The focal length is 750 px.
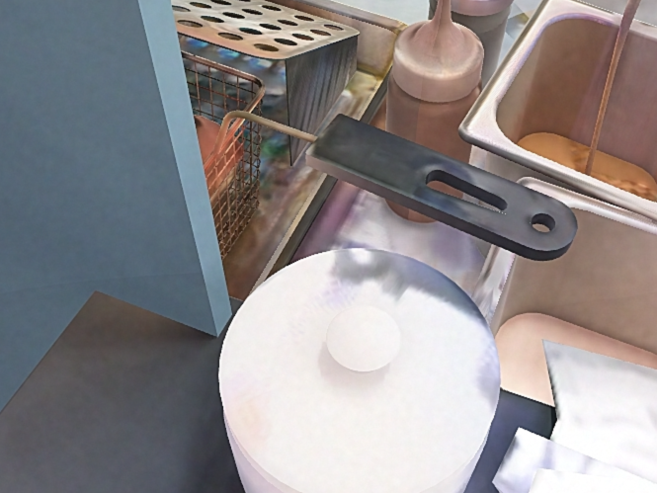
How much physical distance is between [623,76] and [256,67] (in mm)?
327

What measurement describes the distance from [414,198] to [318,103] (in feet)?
0.885

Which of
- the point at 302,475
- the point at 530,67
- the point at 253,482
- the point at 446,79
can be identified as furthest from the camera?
the point at 530,67

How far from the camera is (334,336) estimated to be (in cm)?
22.1

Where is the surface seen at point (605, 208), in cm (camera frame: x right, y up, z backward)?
(16.3, 2.2, -43.2)

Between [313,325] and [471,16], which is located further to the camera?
[471,16]

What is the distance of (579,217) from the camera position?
44.0 cm

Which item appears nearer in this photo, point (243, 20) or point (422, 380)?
point (422, 380)

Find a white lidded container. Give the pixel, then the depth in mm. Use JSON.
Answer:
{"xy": [416, 375], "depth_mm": 227}

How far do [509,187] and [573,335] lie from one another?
0.554 ft

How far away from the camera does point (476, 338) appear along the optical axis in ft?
0.779

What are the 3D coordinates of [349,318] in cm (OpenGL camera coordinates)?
(0.6, -2.1, -22.2)

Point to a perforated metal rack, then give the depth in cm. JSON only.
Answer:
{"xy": [330, 60], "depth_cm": 62.0}

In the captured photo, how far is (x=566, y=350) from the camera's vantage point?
31.7 centimetres

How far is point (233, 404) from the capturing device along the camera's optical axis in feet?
0.741

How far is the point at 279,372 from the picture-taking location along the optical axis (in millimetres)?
229

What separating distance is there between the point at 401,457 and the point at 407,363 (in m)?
0.029

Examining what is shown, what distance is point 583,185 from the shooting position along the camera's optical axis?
43.9cm

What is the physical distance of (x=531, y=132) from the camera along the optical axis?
618mm
